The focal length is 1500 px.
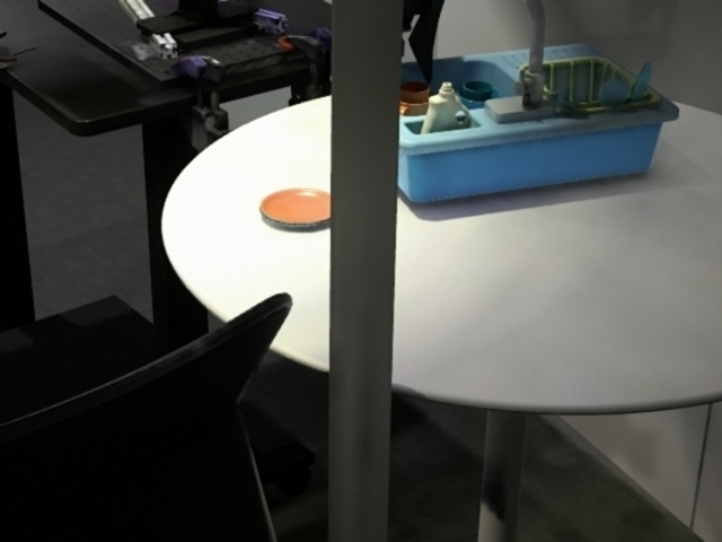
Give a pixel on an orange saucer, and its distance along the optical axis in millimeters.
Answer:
(295, 199), 1903 millimeters

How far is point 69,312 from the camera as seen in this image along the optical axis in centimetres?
337.8

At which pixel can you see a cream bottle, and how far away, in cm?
(443, 116), 186.6 cm

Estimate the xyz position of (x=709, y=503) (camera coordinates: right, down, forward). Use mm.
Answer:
(692, 461, 2975)

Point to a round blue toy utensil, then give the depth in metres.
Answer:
[619, 90], 1.923 metres

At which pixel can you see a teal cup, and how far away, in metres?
[473,89], 2.035 metres

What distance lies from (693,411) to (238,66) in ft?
3.986

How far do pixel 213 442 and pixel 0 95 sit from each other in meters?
1.760

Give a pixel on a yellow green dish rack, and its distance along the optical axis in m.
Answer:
(651, 96), 1.970 m

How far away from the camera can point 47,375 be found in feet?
10.312

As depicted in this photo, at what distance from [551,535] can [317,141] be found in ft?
4.151

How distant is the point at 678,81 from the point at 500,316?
1.268 meters

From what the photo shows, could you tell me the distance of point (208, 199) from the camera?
1912 millimetres

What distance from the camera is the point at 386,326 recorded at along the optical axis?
81.5 centimetres

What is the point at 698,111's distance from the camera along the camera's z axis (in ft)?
7.219

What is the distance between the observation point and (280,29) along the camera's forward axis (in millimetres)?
2434

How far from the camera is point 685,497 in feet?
9.981

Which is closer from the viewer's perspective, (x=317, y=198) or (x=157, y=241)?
(x=317, y=198)

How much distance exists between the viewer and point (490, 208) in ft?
6.237

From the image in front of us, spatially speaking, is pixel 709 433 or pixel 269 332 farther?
pixel 709 433

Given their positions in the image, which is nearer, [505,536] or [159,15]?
[505,536]

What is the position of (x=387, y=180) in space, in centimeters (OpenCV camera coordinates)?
(1.4, -4.7, 77.2)
